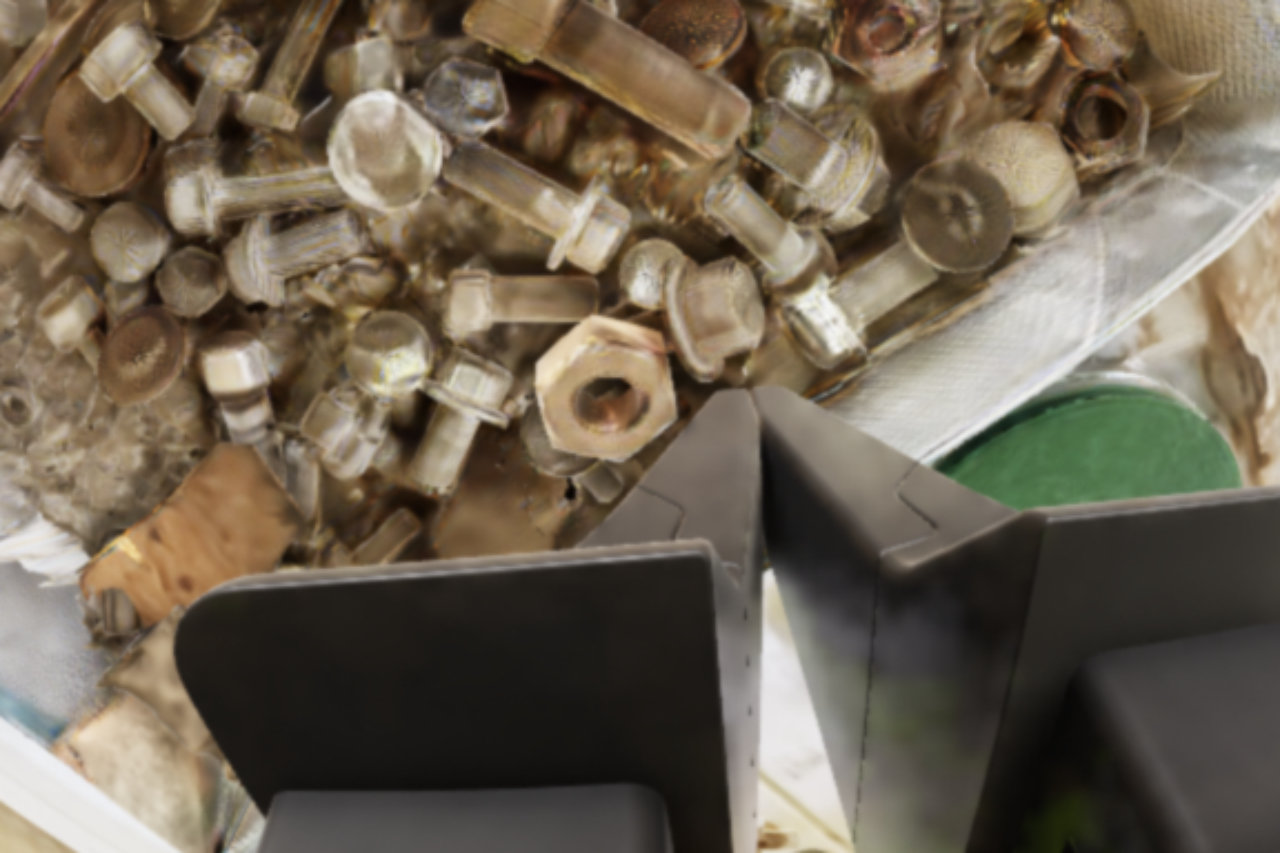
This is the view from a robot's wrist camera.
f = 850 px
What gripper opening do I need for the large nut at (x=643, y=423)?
~0.02 m
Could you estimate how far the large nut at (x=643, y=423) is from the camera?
~0.12 m
